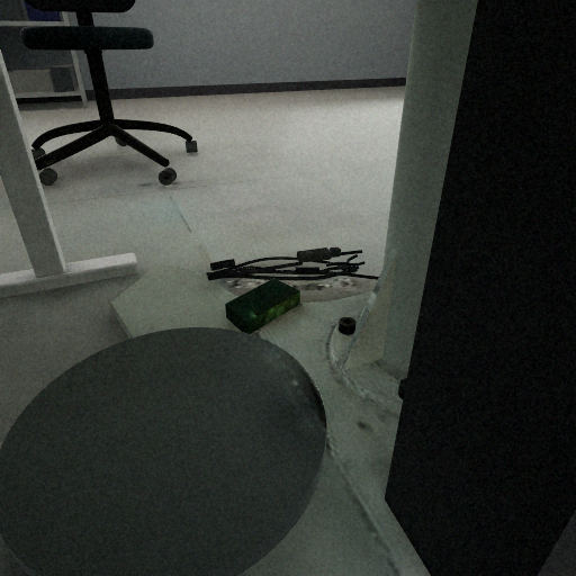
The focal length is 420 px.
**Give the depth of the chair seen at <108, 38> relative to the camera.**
134.3 cm.

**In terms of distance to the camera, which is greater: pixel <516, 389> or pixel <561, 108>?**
Pixel <516, 389>.

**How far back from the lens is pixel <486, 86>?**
21.8 cm.

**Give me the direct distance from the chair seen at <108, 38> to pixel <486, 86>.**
148.3 cm.

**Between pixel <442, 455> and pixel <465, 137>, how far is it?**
22.4 cm.

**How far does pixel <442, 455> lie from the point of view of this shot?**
31.5 cm.

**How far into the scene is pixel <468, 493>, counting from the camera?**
29.3 cm.

